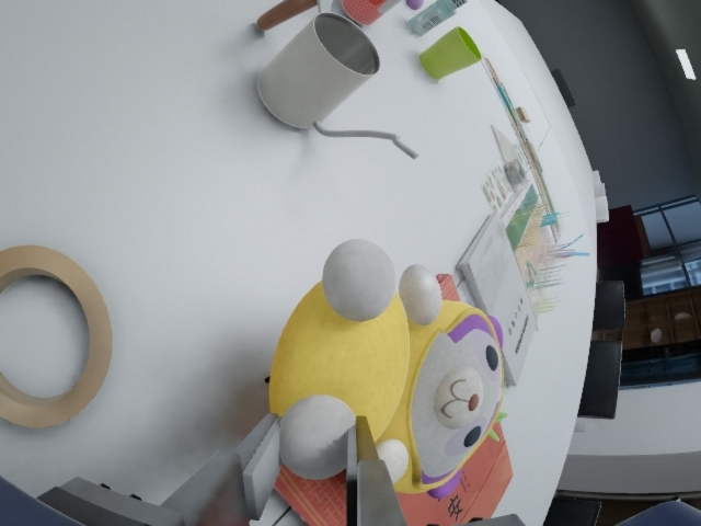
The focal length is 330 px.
Given 60 centimetres, is the white cylindrical container @ (x=297, y=92) nearer the camera than that?
yes
What's the z-distance of the green cup @ (x=458, y=41) from the camera? Roughly is fine. Spell it out.
forty-three centimetres
Distance of the white sticker sheet @ (x=507, y=189) from the lens? Roughly is fine. Spell it out.
sixty-two centimetres
Give me the depth of the grey book @ (x=501, y=272). Roughly is fine. Spell it out.
forty-eight centimetres
I wonder if the long multicoloured strip @ (x=536, y=159) is further away from the camera than the spot at pixel (x=26, y=364).
yes
Identify the one closer to the camera: the spot at pixel (x=529, y=99) or the tan tape roll @ (x=68, y=271).
the tan tape roll @ (x=68, y=271)
